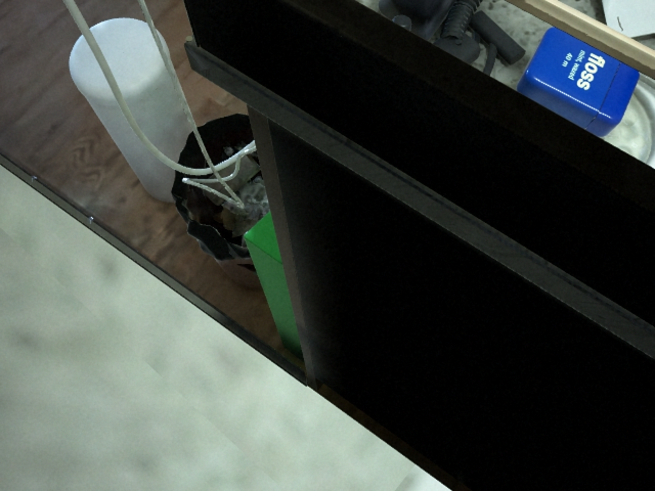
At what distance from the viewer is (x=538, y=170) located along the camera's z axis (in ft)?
0.975

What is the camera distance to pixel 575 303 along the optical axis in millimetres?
367

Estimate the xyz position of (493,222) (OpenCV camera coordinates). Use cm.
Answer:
(8.0, -1.1, 35.8)

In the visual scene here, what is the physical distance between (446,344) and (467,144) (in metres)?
0.280

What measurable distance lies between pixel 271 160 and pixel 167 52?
605mm

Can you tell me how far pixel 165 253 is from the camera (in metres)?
1.285

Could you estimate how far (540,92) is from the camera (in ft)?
1.169

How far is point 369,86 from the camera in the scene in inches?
12.87

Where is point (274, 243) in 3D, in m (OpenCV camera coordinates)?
(-0.059, -0.002, 0.837)

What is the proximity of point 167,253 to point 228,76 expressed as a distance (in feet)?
2.987

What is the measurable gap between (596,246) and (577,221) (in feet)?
0.052

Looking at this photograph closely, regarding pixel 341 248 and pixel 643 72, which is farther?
pixel 341 248

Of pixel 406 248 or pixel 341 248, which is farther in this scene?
pixel 341 248

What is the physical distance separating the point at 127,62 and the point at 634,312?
0.825 meters

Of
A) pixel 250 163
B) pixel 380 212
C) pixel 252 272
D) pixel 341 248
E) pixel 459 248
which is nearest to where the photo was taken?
pixel 459 248

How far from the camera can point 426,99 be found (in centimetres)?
30.7

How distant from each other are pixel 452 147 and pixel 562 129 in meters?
0.051

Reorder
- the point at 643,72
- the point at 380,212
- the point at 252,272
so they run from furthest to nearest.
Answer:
1. the point at 252,272
2. the point at 380,212
3. the point at 643,72

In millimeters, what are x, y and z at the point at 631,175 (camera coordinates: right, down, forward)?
(114, -26, 281)

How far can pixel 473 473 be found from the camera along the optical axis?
0.920 m

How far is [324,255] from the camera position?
1.904 ft

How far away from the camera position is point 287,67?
36.2 centimetres

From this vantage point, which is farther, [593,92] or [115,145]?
[115,145]
